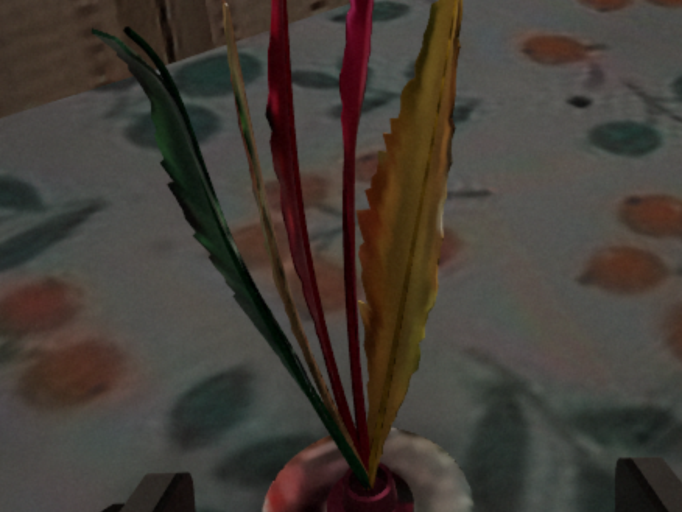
* **shallower of the spot at (147, 268) and the spot at (117, 112):** the spot at (147, 268)
* **shallower of the spot at (634, 327) and the spot at (0, 58):** the spot at (634, 327)
* **shallower of the spot at (536, 305) and the spot at (502, 436):** the spot at (502, 436)
* **the spot at (671, 304) camera distance:** 0.218 meters
